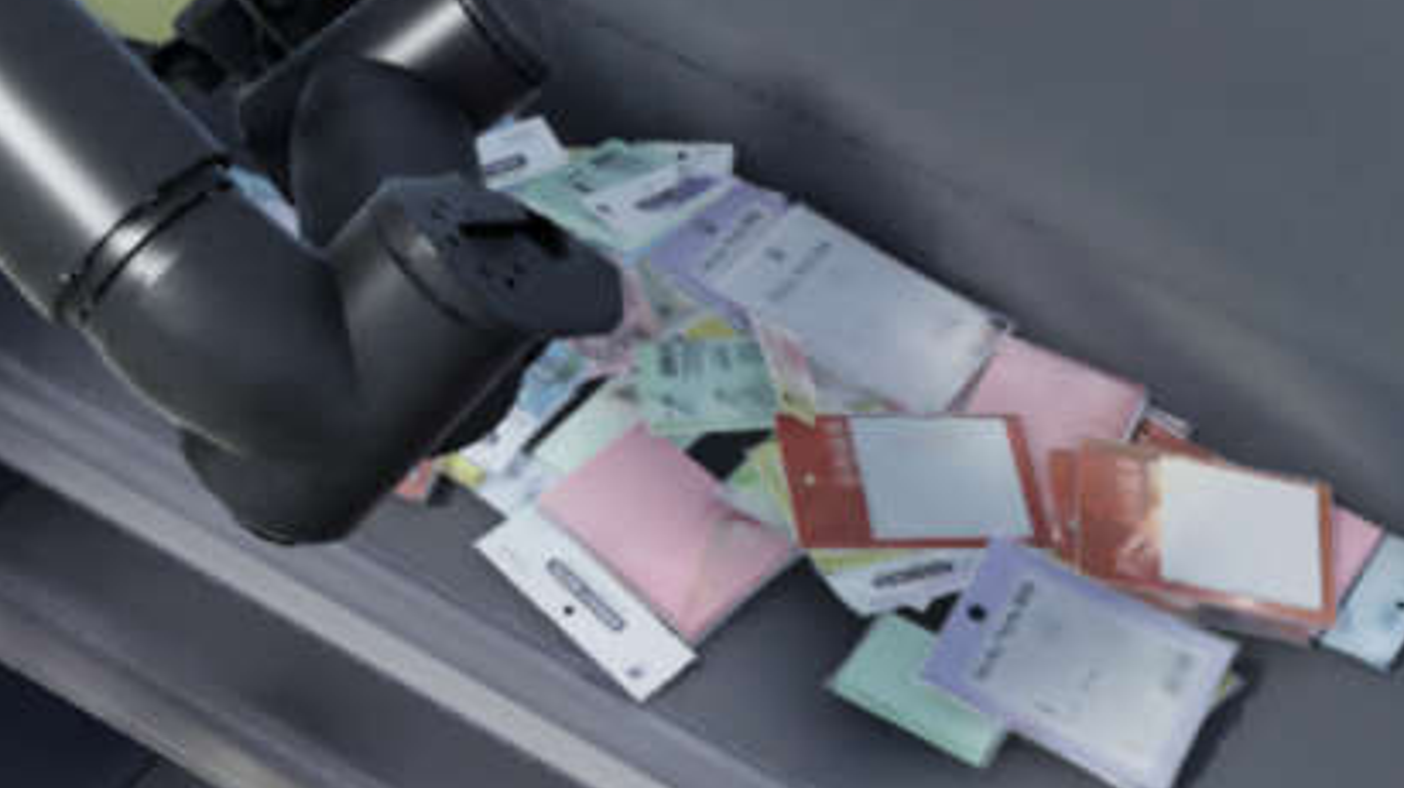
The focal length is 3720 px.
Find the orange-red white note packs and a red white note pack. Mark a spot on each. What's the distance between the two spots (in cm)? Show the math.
Orange-red white note packs: at (1224, 532), depth ≈ 180.4 cm
Red white note pack: at (909, 488), depth ≈ 179.2 cm
Offset in the image plane ≈ 15.5 cm
Depth offset = 180.4 − 179.2 = 1.2 cm
Distance = √(offset in the image plane² + depth offset²) = √(15.5² + 1.2²) = 15.5 cm
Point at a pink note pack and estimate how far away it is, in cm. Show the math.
Position in the image: (563, 536)
Opposite edges: (563, 472), (717, 626)
Span in the image = √((717 − 563)² + (626 − 472)²) = 218 px
Real span ≈ 10.7 cm
Depth = focal length × real span ÷ span in the image = 3720 × 10.7 ÷ 218 = 182.6 cm
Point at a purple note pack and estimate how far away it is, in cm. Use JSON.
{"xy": [744, 217], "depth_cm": 193.2}
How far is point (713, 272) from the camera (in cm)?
189.3
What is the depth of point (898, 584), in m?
1.756
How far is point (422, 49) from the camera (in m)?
1.530
